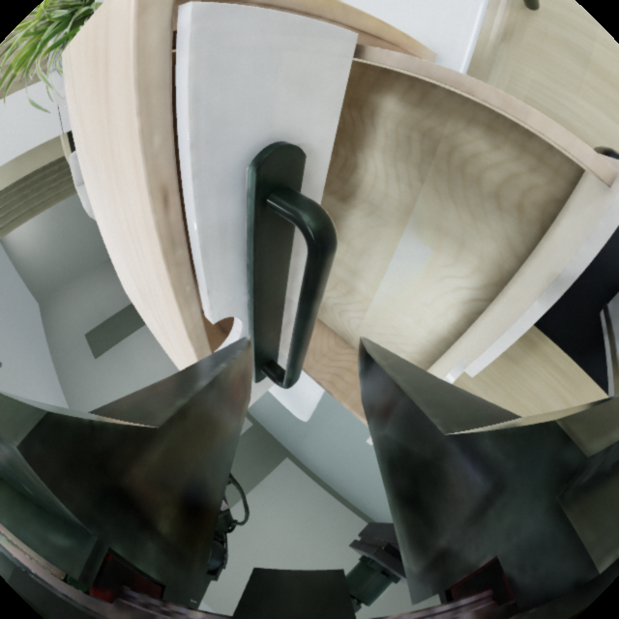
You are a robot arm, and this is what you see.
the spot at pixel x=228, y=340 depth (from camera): 179 millimeters.
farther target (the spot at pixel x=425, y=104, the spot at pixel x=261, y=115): The spot at pixel x=425, y=104.
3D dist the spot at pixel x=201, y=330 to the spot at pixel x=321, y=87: 136 millimeters.
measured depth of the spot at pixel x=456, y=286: 207 millimeters.
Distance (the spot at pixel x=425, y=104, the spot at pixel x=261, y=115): 133 millimeters.
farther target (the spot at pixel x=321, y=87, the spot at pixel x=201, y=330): The spot at pixel x=201, y=330.
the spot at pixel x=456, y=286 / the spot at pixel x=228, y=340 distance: 179 millimeters.
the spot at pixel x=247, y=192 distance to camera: 103 millimeters.
